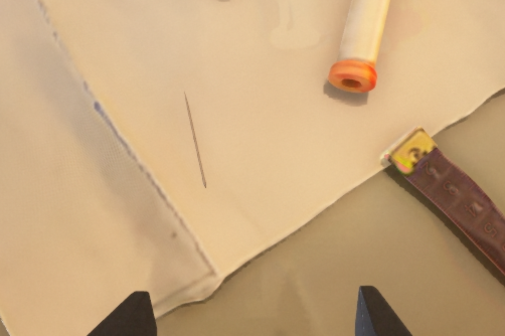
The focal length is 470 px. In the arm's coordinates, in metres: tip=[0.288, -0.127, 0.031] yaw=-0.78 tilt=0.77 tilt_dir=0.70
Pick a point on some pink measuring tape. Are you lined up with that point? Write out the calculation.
Pink measuring tape: pixel (411, 152)
Going straight down, the gripper lands at: (251, 287)
Error right in the image ≈ 0.060 m
Error up in the image ≈ 0.051 m
Image right, in the arm's axes = (cos(yaw), sin(yaw)) = (cos(-0.78), sin(-0.78)) = (0.711, -0.703)
Image up, in the arm's axes = (-sin(yaw), cos(yaw)) = (0.703, 0.711)
Move = error right * image right + error up * image up = 0.060 * (0.711, -0.703) + 0.051 * (0.703, 0.711) = (0.079, -0.006) m
Goal = tip + move = (0.288, -0.127) + (0.079, -0.006) = (0.367, -0.133) m
Length of the move = sqrt(0.079^2 + (-0.006)^2) = 0.079 m
Lined up (within 0.02 m)? 0.079 >= 0.02, so no
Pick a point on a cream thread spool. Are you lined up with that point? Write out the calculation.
Cream thread spool: pixel (359, 20)
Going straight down, the gripper lands at: (251, 287)
Error right in the image ≈ 0.038 m
Error up in the image ≈ 0.098 m
Image right, in the arm's axes = (cos(yaw), sin(yaw)) = (cos(-0.78), sin(-0.78)) = (0.711, -0.703)
Image up, in the arm's axes = (-sin(yaw), cos(yaw)) = (0.703, 0.711)
Move = error right * image right + error up * image up = 0.038 * (0.711, -0.703) + 0.098 * (0.703, 0.711) = (0.096, 0.043) m
Goal = tip + move = (0.288, -0.127) + (0.096, 0.043) = (0.384, -0.084) m
Length of the move = sqrt(0.096^2 + 0.043^2) = 0.105 m
Lined up (within 0.02 m)? 0.105 >= 0.02, so no
